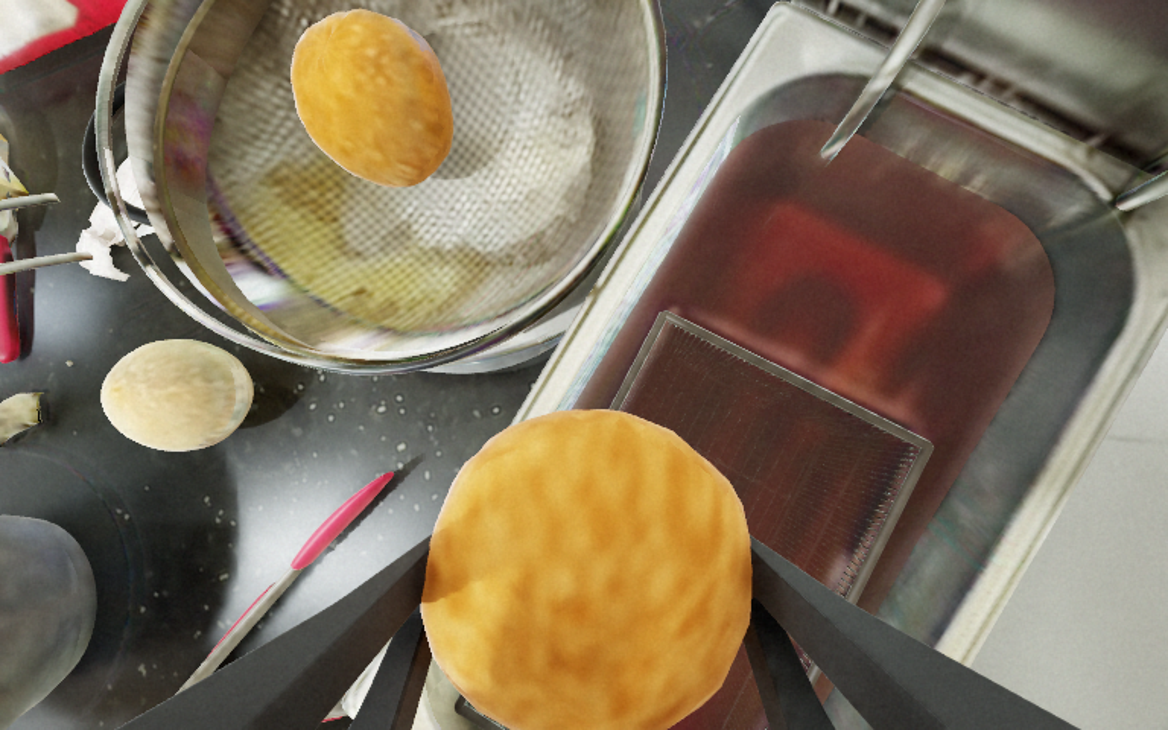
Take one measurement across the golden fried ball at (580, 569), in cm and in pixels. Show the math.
Real size ≈ 6.8 cm
Edge pixels: (425, 569), (750, 569)
Size in pixels = 750 − 425 = 325 px
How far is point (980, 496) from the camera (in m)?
0.152
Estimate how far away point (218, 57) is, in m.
0.213
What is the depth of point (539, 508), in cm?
7.6
